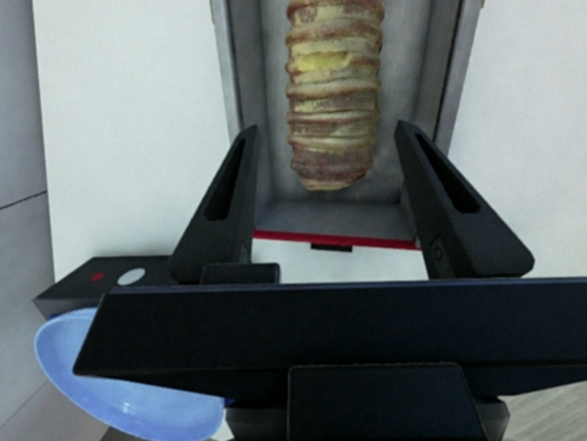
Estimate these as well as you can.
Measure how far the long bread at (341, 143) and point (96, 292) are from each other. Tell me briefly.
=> Around 11.2in, point to point.
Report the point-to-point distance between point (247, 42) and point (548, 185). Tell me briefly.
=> Looks like 10.2in.
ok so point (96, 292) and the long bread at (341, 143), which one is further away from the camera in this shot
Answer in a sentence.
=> It would be point (96, 292).
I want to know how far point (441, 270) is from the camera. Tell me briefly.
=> Somewhere near 3.2in.
